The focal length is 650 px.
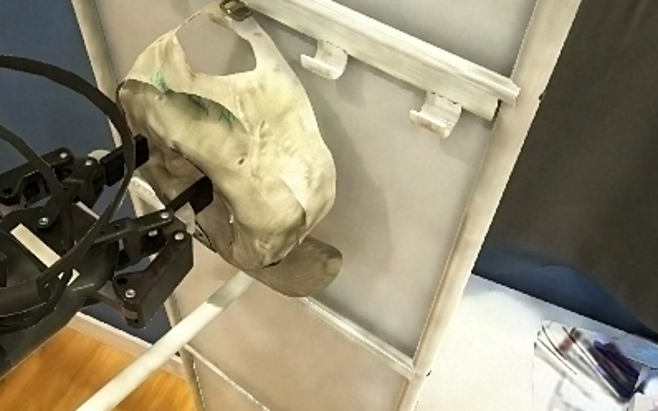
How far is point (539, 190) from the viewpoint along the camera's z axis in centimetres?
73.6

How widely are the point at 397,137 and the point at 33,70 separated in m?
0.28

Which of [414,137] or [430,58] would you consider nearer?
[430,58]

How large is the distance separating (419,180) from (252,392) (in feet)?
2.19

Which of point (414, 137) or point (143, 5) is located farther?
point (143, 5)

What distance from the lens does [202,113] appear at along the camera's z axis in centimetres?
38.8

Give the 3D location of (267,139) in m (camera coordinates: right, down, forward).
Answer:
(-0.036, -0.038, 0.372)

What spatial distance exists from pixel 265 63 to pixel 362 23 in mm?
66

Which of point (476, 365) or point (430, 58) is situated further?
point (476, 365)

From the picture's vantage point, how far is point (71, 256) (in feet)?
0.78

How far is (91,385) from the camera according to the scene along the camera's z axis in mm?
1566

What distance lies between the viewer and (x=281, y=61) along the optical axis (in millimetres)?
398

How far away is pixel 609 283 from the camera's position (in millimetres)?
834

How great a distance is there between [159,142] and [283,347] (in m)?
0.43

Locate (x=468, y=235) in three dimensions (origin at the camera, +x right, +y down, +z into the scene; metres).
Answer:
(0.088, 0.019, 0.423)

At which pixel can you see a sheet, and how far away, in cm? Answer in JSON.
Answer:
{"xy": [572, 395], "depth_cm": 89.2}

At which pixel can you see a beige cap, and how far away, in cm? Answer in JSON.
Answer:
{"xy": [242, 116], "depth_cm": 36.2}

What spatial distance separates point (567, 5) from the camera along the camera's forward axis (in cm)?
28.8

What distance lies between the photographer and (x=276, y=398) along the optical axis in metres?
0.95
